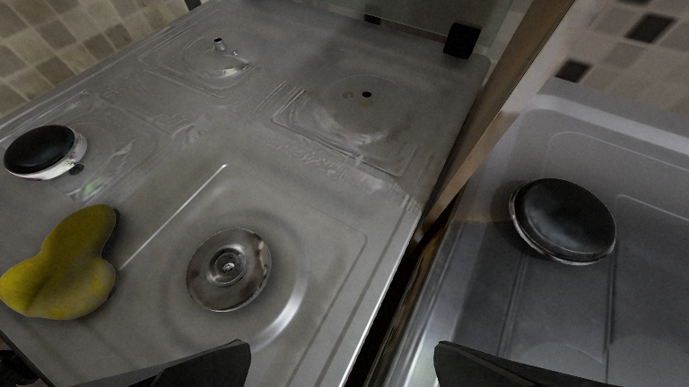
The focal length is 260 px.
The direct distance between the yellow sponge at pixel (73,252) and the large black burner cap at pixel (558,202) works out to 436 mm.
Going straight from the gas stove at pixel (257,55) to the small black burner cap at pixel (24,155) covers 297 mm.
In the comparison between the large black burner cap at pixel (558,202) and the gas stove at pixel (257,55), the closer to the camera is the large black burner cap.
